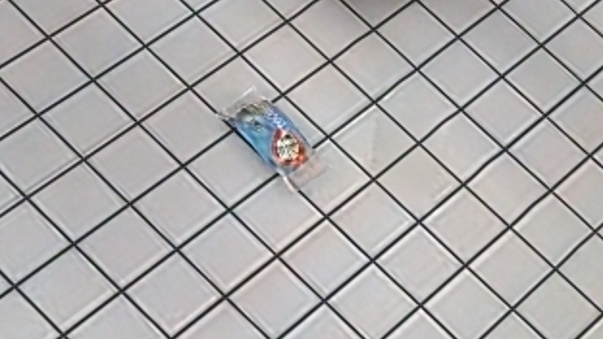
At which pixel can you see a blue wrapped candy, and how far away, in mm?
(266, 137), 1197 mm

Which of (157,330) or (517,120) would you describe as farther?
(517,120)

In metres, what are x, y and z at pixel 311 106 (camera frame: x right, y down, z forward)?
(0.006, -0.038, 1.235)

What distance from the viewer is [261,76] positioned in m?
1.236

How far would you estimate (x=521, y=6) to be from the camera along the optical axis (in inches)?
53.37

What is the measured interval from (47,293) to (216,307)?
0.320 feet

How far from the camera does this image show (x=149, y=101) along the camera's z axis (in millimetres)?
1193

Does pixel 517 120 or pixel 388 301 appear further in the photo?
pixel 517 120

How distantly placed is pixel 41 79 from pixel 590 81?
0.379m

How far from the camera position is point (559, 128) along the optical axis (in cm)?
130.0

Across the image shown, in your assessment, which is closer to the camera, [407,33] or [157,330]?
[157,330]

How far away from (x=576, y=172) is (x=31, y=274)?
1.242ft

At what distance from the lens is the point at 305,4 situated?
1285mm

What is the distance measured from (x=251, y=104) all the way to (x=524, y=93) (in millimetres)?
199

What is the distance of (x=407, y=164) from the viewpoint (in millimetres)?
1235

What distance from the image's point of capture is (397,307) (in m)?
1.166

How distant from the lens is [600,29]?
53.91 inches

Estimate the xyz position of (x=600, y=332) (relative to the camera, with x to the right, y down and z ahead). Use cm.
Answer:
(17.9, 9.8, 120.9)
